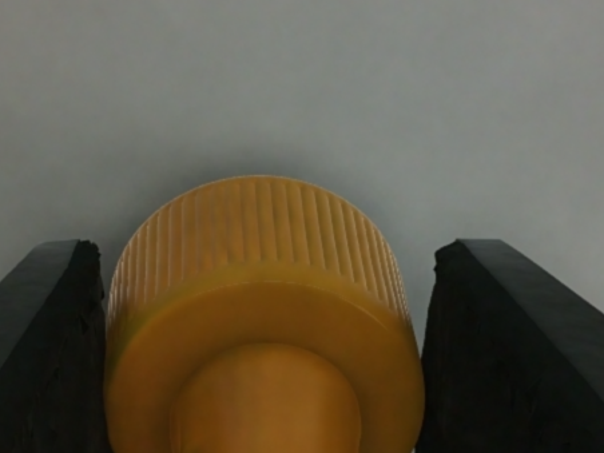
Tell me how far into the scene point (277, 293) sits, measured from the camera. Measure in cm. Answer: 8.6
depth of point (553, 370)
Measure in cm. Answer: 6.9
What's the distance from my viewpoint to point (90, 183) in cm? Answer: 11.7
